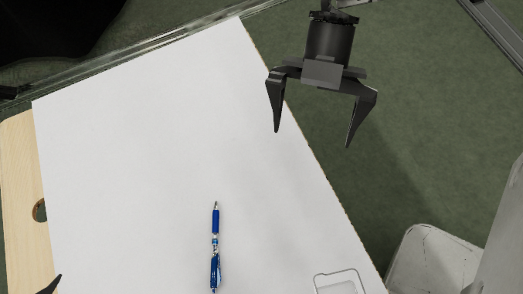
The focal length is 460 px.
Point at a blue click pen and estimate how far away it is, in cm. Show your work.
Position in the image: (214, 261)
Edge pixels: (215, 200), (215, 288)
Size in pixels = 288 − 200 = 88 px
Real size ≈ 14.0 cm
Depth = focal length × real size ÷ size in pixels = 460 × 14.0 ÷ 88 = 73.2 cm
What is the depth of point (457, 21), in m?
1.65
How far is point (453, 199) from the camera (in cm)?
133.6
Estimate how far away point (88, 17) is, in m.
1.83
